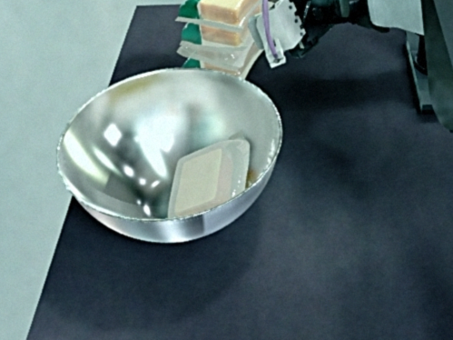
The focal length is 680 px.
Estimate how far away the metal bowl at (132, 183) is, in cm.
86.2
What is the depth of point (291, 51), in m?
0.945
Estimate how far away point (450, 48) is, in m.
0.566
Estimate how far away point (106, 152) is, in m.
0.934
